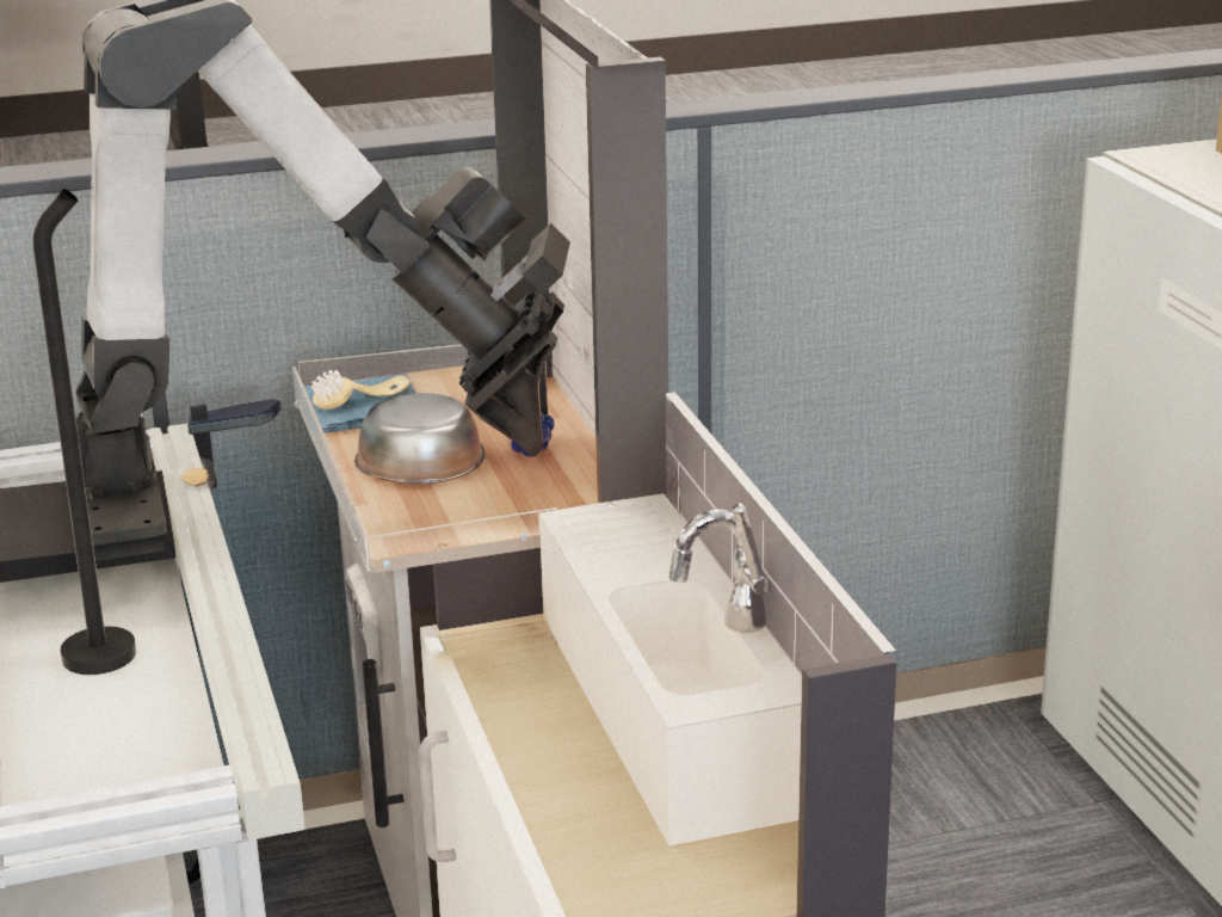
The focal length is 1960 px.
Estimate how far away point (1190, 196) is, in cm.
186.3
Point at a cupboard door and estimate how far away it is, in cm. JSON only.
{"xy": [457, 763], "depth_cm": 158.5}
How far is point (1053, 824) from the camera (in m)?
2.153
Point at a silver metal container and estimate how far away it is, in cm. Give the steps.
Position in the image: (423, 424)
Edge pixels: (359, 438), (479, 438)
Span in the image = 479 − 359 = 120 px
Physical span ≈ 10.8 cm
Distance from the camera = focal length × physical span / span in the image = 1960 × 10.8 / 120 = 176.4 cm
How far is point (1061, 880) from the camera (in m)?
2.063
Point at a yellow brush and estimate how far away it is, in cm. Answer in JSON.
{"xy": [326, 398], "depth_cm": 188.9}
